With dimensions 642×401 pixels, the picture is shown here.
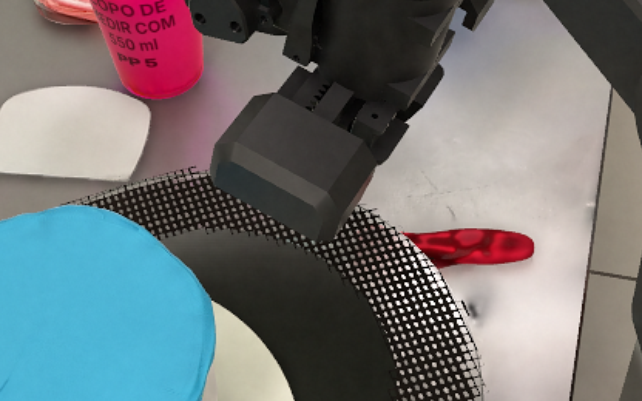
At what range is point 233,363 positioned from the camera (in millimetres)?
650

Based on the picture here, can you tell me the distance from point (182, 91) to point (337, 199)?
401mm

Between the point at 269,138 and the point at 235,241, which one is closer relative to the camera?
the point at 269,138

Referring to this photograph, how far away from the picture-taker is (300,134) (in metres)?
0.54

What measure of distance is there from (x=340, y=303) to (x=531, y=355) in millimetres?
151

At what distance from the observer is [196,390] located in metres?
0.53

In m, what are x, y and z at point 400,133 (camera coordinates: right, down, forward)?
(0.036, -0.031, 0.594)

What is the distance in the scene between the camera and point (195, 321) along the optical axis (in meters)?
0.55

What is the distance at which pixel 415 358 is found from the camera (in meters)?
0.66

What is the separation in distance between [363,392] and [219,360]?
0.07 meters

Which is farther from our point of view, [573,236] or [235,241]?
[573,236]

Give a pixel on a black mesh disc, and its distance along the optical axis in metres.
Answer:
(344,363), 0.655 metres

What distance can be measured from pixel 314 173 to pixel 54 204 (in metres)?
0.36

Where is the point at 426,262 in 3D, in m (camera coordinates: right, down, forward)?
(0.056, 0.033, 0.692)

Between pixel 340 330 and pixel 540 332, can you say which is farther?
pixel 540 332

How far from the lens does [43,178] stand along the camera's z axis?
0.87 m

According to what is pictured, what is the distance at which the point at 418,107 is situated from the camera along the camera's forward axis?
2.000 feet

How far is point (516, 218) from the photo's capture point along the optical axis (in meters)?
0.83

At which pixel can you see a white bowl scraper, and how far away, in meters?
(37, 138), 0.886 meters
